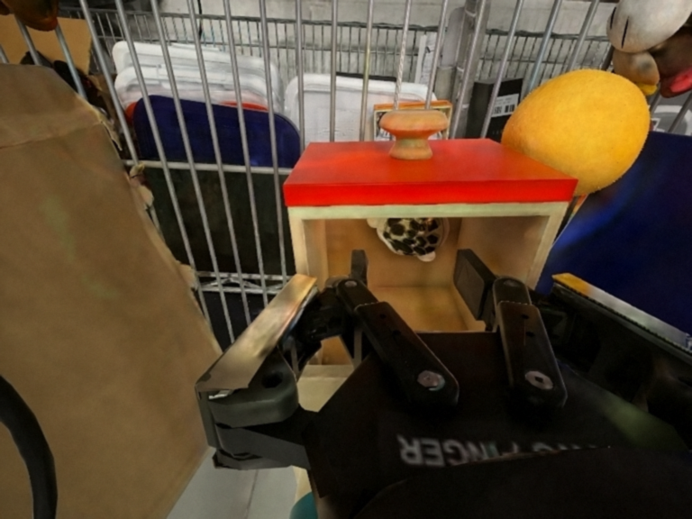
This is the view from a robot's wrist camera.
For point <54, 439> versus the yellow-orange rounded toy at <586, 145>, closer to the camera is the yellow-orange rounded toy at <586, 145>.
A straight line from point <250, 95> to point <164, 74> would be 15.3 centimeters long.
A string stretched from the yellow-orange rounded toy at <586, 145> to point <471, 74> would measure 62.5 centimeters.
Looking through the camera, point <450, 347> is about 8.9 centimeters away.
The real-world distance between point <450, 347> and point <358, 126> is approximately 56.1 centimeters.
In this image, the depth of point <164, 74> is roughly 52.0 centimeters.
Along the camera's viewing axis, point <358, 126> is 57.2 centimeters out.
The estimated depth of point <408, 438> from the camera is 6.3 centimeters.
